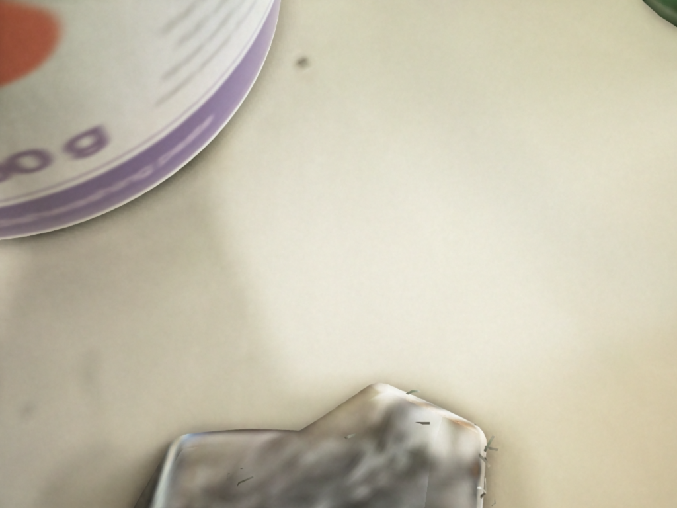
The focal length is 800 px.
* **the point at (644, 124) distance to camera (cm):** 13.4
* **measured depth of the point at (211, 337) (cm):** 12.2
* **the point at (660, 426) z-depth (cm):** 12.0
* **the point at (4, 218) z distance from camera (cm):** 11.3
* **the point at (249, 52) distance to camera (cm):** 11.7
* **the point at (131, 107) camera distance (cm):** 9.7
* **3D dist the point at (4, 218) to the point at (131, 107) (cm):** 3.0
